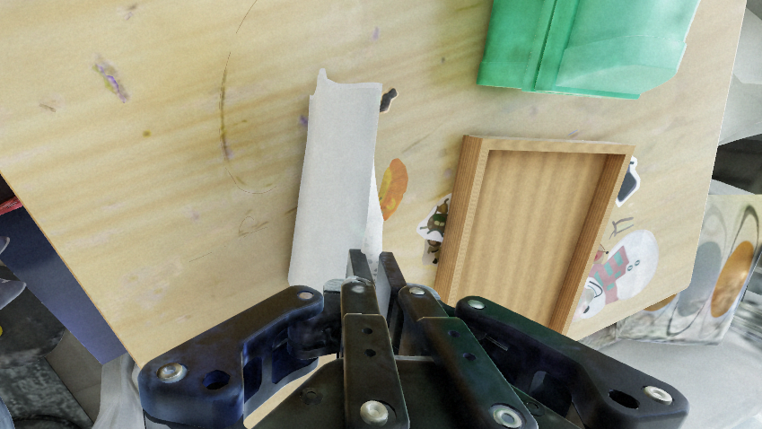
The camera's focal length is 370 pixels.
**How should the jaws travel relative to themselves to get to the green toy chest at column 609, row 16? I need it in centimeters.**
Right by 13.3 cm, up by 11.6 cm and forward by 7.2 cm.

**Give me the depth of the wooden tray wall at column 461, row 204. I need it in centimeters.**
30.9 cm.

**How much left-right adjustment before the fingers are lined up with the wooden tray wall at column 461, row 204? I need it in centimeters.**
Right by 9.5 cm.

